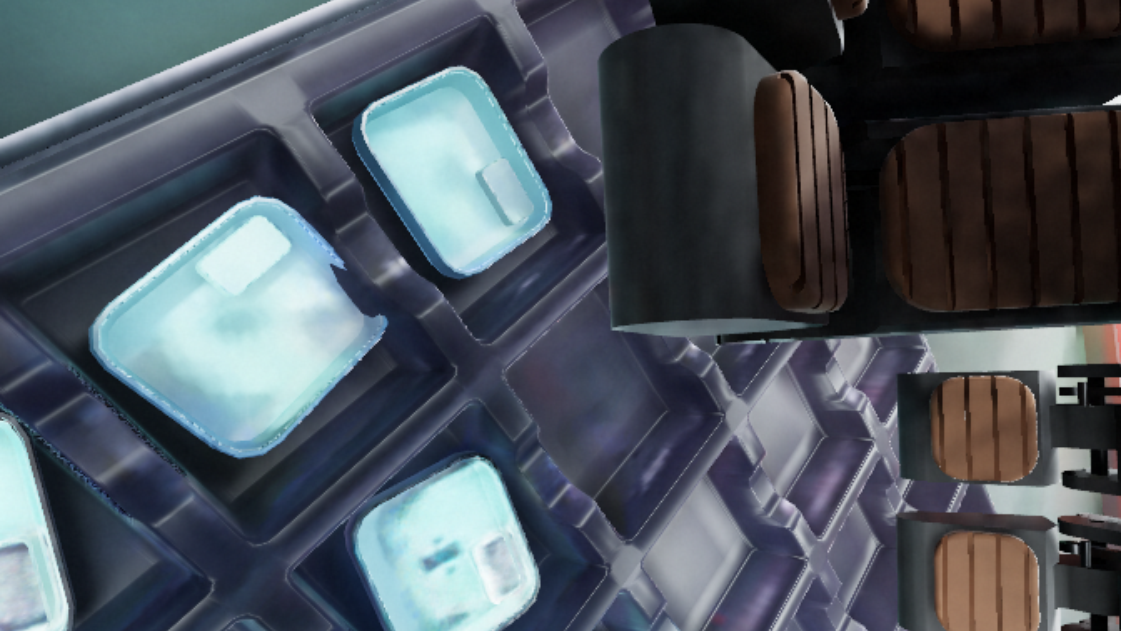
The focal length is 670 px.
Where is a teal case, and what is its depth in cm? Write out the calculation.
Location: (234, 341)
Edges: (158, 408), (326, 240)
Size in the image = √((326 - 158)² + (408 - 240)²) = 238 px
Real size ≈ 4.5 cm
Distance from the camera = focal length · real size / size in the image = 670 · 4.5 / 238 = 12.7 cm
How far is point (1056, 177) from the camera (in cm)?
6.1
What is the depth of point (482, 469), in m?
0.169
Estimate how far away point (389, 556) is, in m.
0.155
